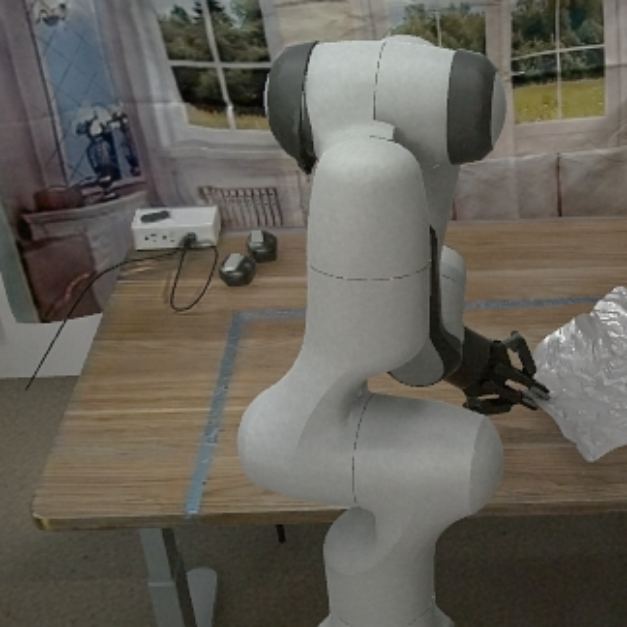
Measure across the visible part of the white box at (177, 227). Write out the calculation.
True size ≈ 14.7 cm
Opposite edges: (131, 230), (220, 226)
Size in the image = sqrt((220 - 131)^2 + (230 - 226)^2) = 89 px
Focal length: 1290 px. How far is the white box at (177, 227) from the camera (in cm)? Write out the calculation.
Distance from the camera = focal length * true size / size in the image = 1290 * 14.7 / 89 = 213.1 cm
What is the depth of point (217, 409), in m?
1.858
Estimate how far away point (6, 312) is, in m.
3.217
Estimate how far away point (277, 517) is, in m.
1.690
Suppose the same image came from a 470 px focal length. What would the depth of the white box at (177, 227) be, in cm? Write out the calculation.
Distance from the camera = focal length * true size / size in the image = 470 * 14.7 / 89 = 77.6 cm
